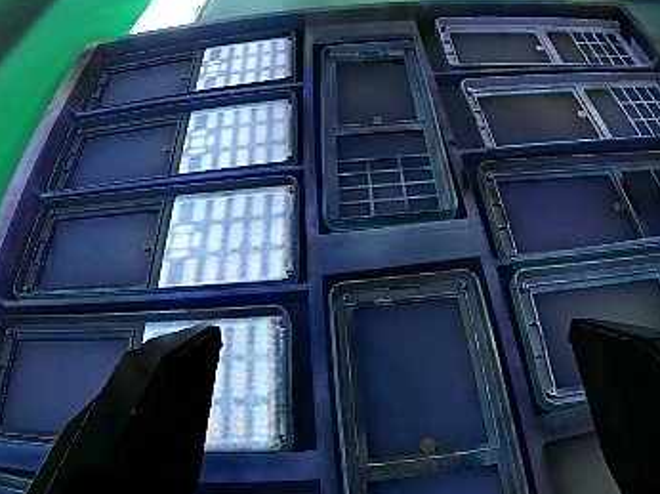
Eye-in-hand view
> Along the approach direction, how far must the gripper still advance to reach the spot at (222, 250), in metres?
About 0.097 m
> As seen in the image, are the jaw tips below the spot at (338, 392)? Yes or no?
No
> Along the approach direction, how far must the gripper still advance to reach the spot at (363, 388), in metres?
About 0.049 m
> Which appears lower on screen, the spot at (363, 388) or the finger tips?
The spot at (363, 388)
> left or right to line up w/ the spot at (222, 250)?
Left
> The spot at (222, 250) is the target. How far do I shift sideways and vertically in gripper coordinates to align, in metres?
Left by 0.066 m, then down by 0.022 m
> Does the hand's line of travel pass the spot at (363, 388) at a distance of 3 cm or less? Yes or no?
No
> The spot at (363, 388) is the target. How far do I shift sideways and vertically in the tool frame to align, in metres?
Left by 0.010 m, then down by 0.053 m
